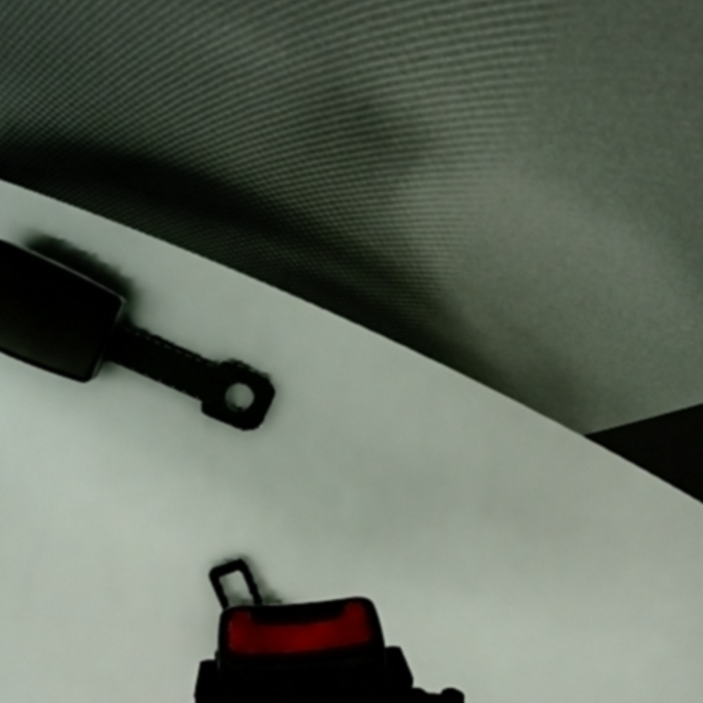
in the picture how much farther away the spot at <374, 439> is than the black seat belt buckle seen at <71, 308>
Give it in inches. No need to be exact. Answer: The spot at <374, 439> is 2 in farther back.
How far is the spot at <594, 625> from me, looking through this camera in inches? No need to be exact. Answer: Approximately 12 in.
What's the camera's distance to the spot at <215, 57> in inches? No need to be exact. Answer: Somewhere near 8 in.
